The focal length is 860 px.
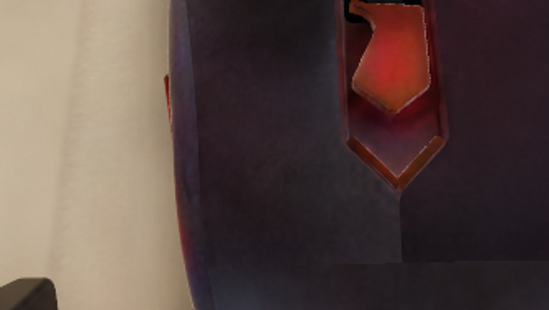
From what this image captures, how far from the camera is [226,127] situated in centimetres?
12.0

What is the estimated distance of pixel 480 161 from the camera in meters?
0.112

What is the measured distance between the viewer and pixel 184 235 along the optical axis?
0.395ft

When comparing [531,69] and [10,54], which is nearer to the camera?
[531,69]

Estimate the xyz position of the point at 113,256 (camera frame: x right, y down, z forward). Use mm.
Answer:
(-28, 18, 151)

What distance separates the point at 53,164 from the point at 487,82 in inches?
3.09

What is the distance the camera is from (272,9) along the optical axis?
0.127m

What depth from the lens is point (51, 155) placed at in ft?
0.506

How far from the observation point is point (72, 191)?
153 millimetres

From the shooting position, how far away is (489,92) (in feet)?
0.382

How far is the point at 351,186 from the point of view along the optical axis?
111mm

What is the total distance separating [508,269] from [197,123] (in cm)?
4.7

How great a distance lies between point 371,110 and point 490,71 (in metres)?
0.018

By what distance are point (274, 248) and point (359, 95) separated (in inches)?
0.95

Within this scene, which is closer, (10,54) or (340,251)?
(340,251)

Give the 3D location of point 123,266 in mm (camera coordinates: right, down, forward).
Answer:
(-26, 19, 150)

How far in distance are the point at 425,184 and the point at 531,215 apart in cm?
1.5

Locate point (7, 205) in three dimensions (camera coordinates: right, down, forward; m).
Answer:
(-0.047, 0.009, 0.153)

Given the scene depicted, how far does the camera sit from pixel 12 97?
0.156m
